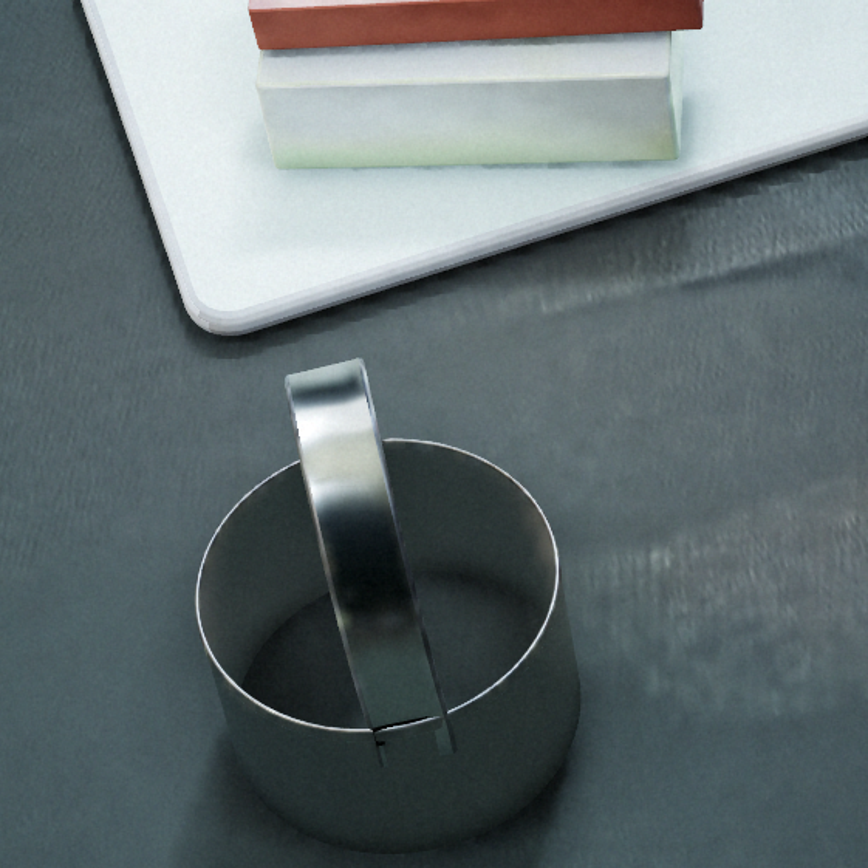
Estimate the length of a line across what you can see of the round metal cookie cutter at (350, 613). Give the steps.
True span ≈ 5.7 cm
Edge pixels: (204, 649), (560, 564)
Span in pixels = √((560 − 204)² + (649 − 564)²) = 366 px
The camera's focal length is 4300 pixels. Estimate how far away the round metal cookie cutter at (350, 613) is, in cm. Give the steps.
Depth = focal length × true span ÷ span in pixels = 4300 × 5.7 ÷ 366 = 67.0 cm
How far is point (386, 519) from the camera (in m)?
0.618
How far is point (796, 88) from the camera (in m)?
0.739
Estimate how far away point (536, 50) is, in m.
0.723
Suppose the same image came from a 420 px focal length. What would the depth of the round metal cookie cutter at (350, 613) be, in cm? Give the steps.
Depth = focal length × true span ÷ span in pixels = 420 × 5.7 ÷ 366 = 6.5 cm
